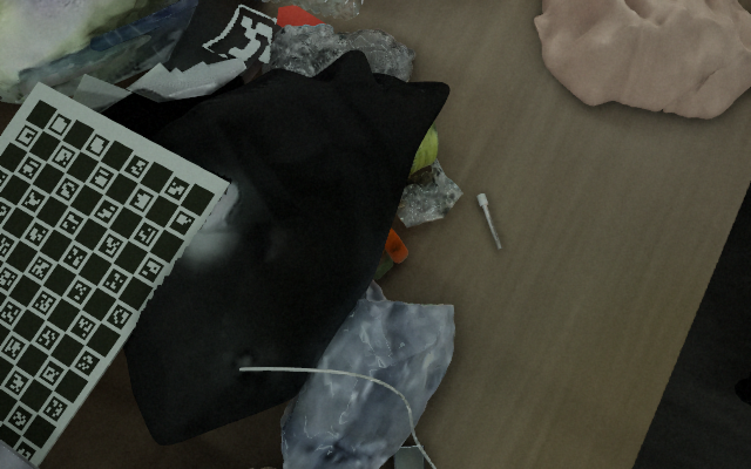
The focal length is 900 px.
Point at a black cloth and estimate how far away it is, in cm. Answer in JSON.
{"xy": [288, 134], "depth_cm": 71.2}
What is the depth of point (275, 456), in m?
0.786
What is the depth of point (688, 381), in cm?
148.7
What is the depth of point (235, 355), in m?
0.654
